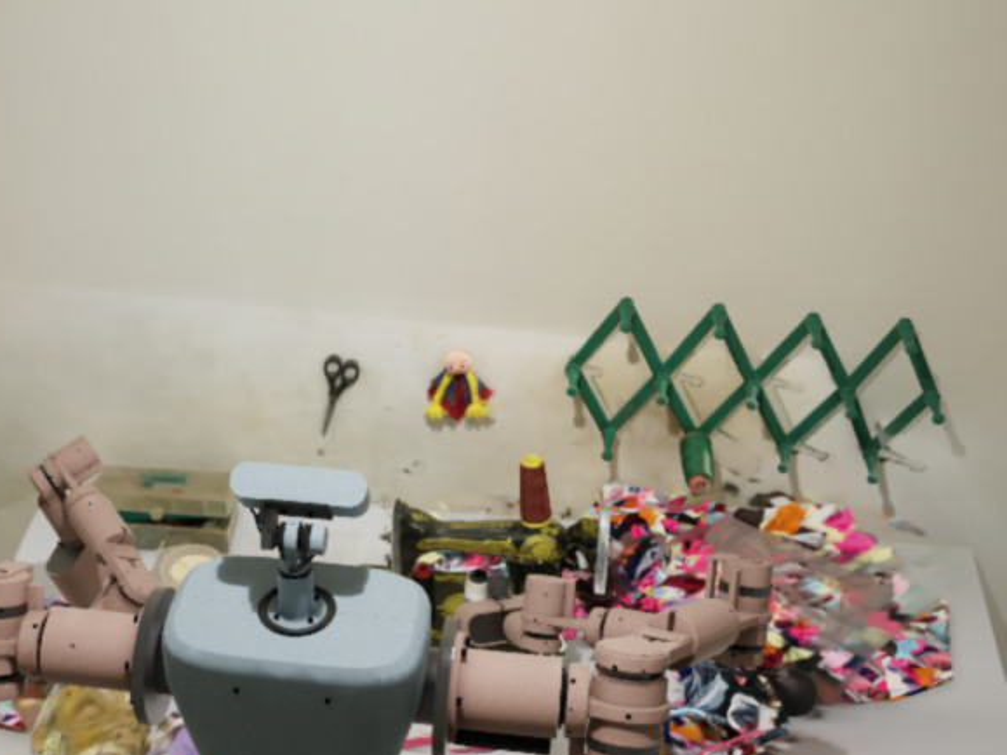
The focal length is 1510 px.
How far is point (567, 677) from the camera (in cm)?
174.5
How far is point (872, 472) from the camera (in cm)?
269.1
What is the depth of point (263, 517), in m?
1.682
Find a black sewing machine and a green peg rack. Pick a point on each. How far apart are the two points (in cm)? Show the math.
Black sewing machine: at (546, 554), depth ≈ 247.3 cm
Green peg rack: at (861, 427), depth ≈ 270.6 cm
Offset across the image ≈ 63.0 cm
Depth offset = 270.6 - 247.3 = 23.3 cm
Total distance = √(offset across the image² + depth offset²) = √(63.0² + 23.3²) = 67.2 cm
